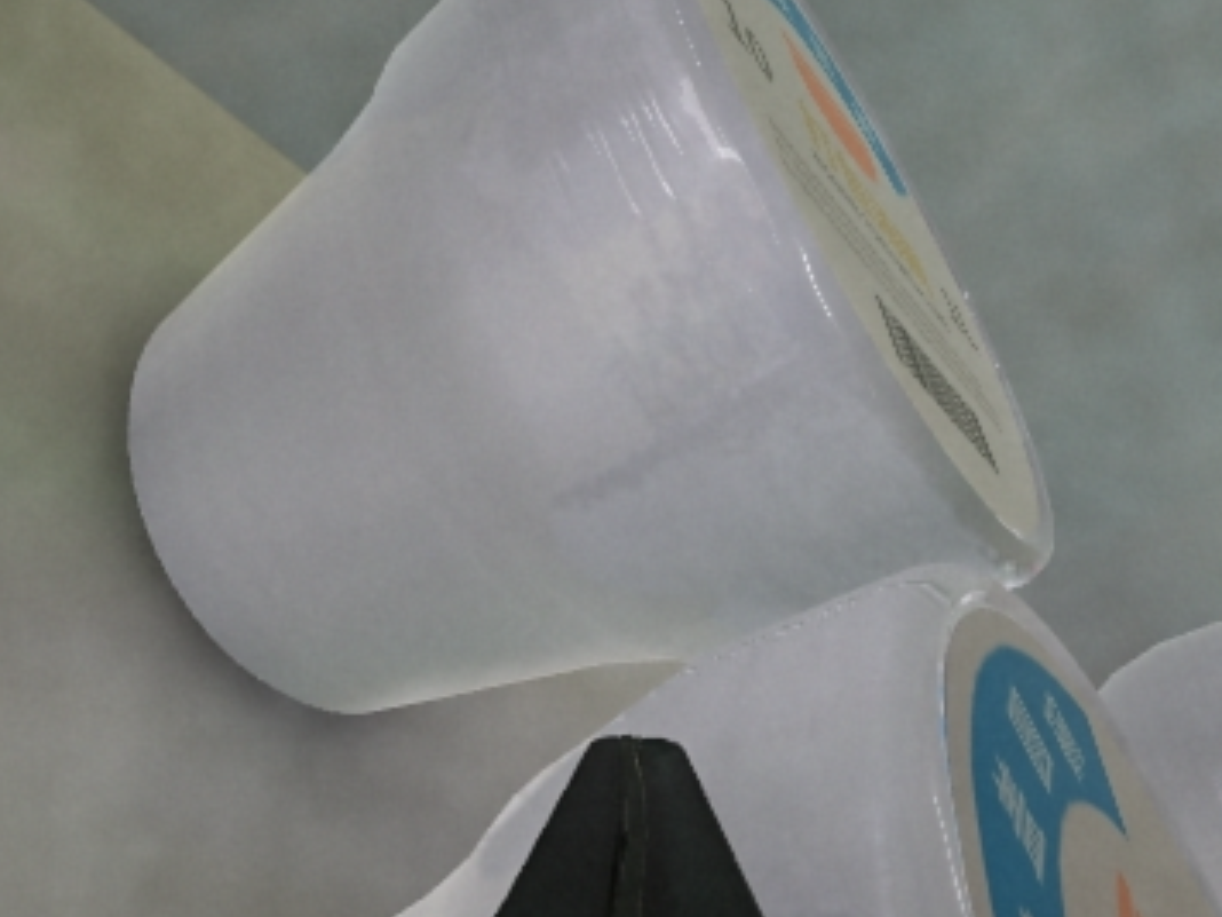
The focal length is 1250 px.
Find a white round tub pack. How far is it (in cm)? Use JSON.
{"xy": [633, 376], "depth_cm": 16.5}
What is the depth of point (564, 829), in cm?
7.9
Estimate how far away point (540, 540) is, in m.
0.184
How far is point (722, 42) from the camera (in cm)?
17.3
